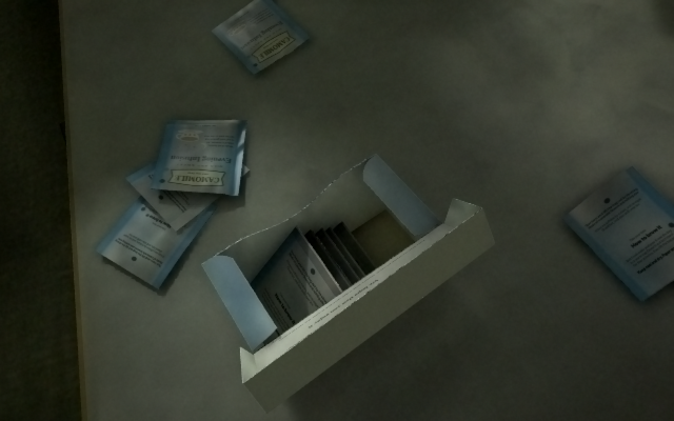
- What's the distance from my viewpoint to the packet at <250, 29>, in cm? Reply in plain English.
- About 54.4 centimetres from the camera.
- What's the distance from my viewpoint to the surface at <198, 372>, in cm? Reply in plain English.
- About 41.3 centimetres from the camera.
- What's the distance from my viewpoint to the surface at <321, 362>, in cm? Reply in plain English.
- About 26.5 centimetres from the camera.
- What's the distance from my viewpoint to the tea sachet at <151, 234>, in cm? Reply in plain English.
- About 46.2 centimetres from the camera.
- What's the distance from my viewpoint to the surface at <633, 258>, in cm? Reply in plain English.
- About 40.0 centimetres from the camera.
